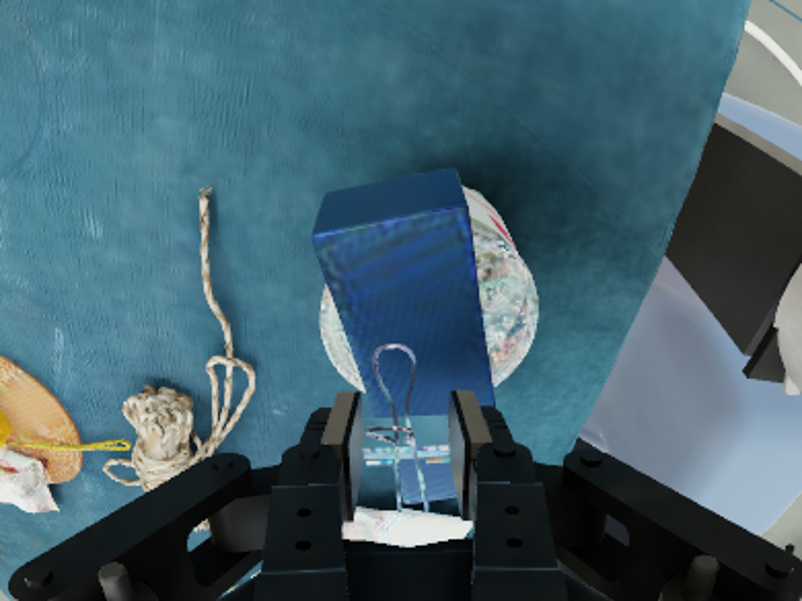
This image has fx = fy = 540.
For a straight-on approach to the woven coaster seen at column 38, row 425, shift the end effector 308 millimetres to the left and 104 millimetres down.
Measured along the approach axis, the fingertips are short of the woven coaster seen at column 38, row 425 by 202 millimetres.
